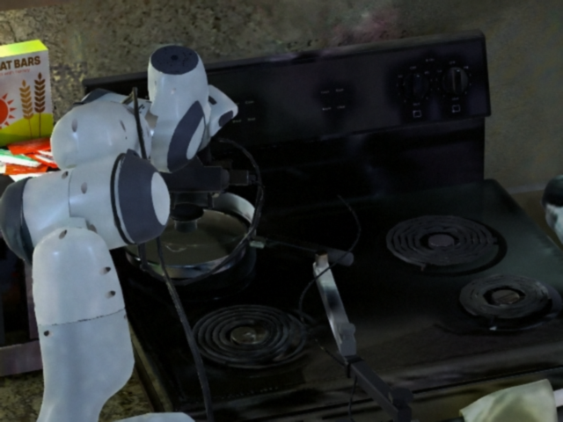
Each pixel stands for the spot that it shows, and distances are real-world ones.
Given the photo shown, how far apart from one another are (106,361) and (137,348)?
75.3 centimetres

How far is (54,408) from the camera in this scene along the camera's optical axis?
7.960 ft

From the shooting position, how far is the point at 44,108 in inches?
128.29

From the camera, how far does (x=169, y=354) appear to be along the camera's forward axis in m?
3.114

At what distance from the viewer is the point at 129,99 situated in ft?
9.037

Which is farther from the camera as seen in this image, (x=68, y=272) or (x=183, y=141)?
(x=183, y=141)

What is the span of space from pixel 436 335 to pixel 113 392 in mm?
842

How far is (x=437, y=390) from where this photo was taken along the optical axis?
3083mm

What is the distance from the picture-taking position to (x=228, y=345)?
3.120m

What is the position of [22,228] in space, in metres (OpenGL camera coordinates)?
(-0.322, -0.021, -2.488)

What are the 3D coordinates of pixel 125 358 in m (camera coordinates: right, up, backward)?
(-0.190, -0.180, -2.440)

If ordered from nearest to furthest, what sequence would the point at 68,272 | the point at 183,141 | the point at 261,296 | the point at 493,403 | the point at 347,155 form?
1. the point at 68,272
2. the point at 183,141
3. the point at 493,403
4. the point at 261,296
5. the point at 347,155

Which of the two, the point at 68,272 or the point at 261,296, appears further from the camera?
the point at 261,296

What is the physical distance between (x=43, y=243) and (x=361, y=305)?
0.919 m

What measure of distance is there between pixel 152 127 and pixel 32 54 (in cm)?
43.3

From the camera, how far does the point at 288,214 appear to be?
3533 millimetres

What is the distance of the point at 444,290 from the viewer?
3.280m

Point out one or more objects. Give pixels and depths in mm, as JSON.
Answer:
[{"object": "stove knob", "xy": [415, 83], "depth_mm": 3473}, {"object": "sachet", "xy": [40, 168], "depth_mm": 3177}]
